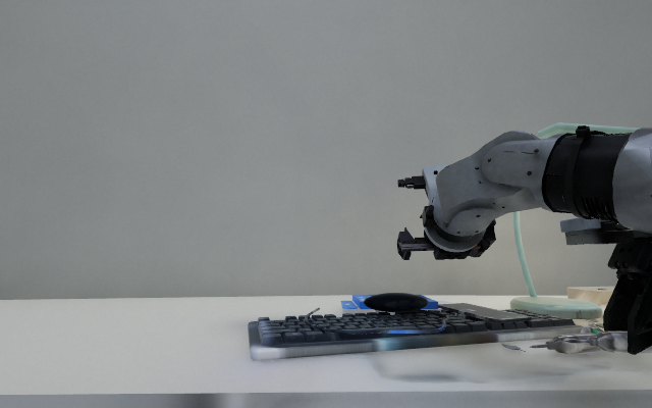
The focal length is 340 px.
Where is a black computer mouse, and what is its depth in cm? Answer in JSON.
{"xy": [398, 305], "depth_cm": 48.9}
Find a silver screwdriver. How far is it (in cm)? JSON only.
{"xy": [608, 338], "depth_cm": 31.7}
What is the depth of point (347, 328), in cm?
40.2
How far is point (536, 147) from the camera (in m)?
0.25
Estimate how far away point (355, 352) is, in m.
0.36
